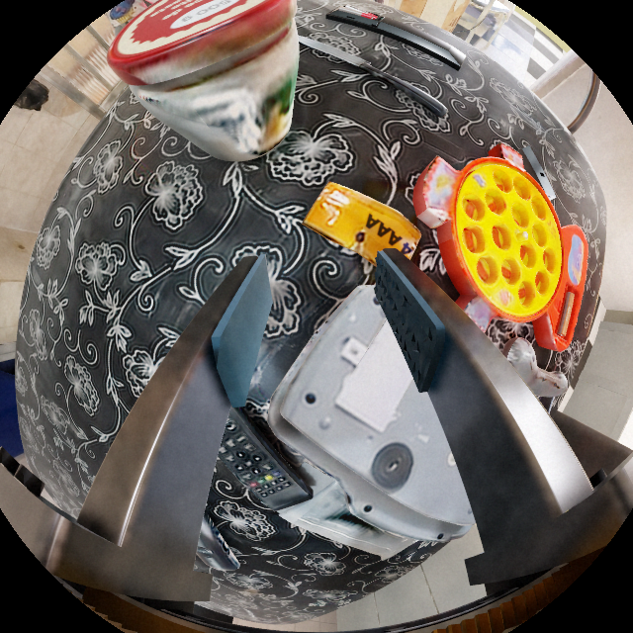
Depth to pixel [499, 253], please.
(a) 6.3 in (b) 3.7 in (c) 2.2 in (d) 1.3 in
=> (a) 6.3 in
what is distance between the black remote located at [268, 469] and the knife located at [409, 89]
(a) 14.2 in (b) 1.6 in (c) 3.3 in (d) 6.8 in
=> (a) 14.2 in
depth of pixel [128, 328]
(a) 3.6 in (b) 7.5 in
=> (b) 7.5 in
